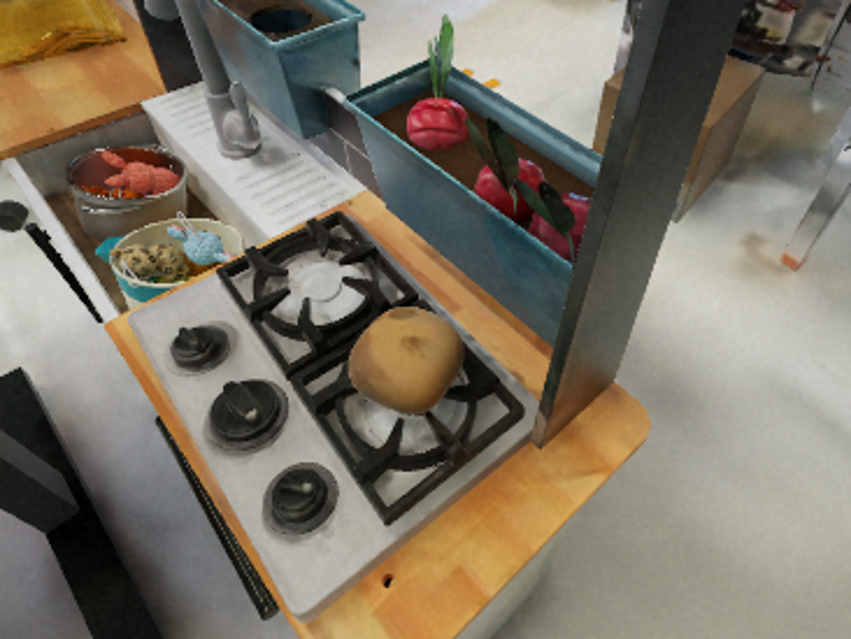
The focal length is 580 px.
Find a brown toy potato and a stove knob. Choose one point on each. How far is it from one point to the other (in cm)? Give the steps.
Brown toy potato: pixel (424, 356), depth: about 40.1 cm
Stove knob: pixel (254, 414), depth: about 42.0 cm
Offset in the image plane: about 13.3 cm
Depth offset = 42.0 - 40.1 = 1.9 cm
Total distance = sqrt(offset in the image plane^2 + depth offset^2) = sqrt(13.3^2 + 1.9^2) = 13.4 cm
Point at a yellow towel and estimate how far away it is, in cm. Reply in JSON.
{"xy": [66, 15], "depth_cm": 80.6}
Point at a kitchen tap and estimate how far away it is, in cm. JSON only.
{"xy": [168, 1], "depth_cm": 61.4}
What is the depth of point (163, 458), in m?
1.02
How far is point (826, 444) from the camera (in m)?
1.09
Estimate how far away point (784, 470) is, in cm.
105.7
